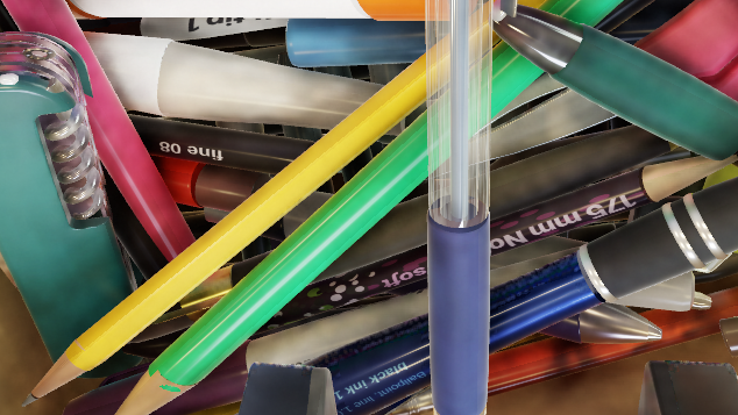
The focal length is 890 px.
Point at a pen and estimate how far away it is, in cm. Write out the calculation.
Location: (623, 87)
Edges: (637, 125), (668, 63)
Apparent size = √((668 − 637)² + (125 − 63)²) = 69 px
True size ≈ 1.1 cm
Distance = focal length × true size ÷ apparent size = 890 × 1.1 ÷ 69 = 14.2 cm
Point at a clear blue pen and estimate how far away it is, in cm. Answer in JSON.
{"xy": [458, 395], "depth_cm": 15.0}
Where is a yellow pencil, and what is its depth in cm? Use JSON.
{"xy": [163, 298], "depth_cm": 16.5}
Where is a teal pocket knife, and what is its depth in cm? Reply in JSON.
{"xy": [41, 161], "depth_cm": 15.8}
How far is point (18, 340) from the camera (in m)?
0.201
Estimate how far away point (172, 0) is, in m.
0.165
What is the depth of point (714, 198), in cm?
14.7
